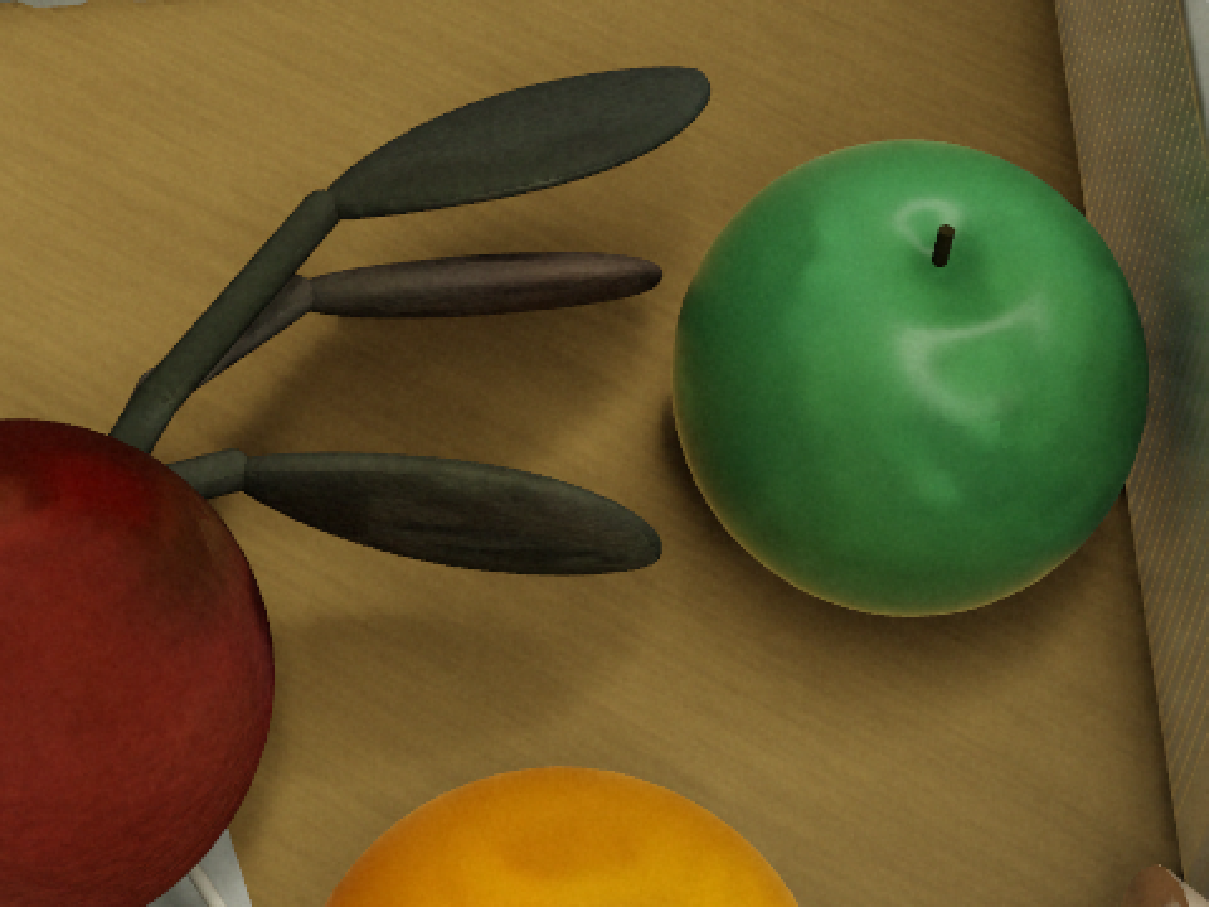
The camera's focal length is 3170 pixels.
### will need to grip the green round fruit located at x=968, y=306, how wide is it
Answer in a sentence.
The estimated width of the green round fruit located at x=968, y=306 is 76 millimeters.

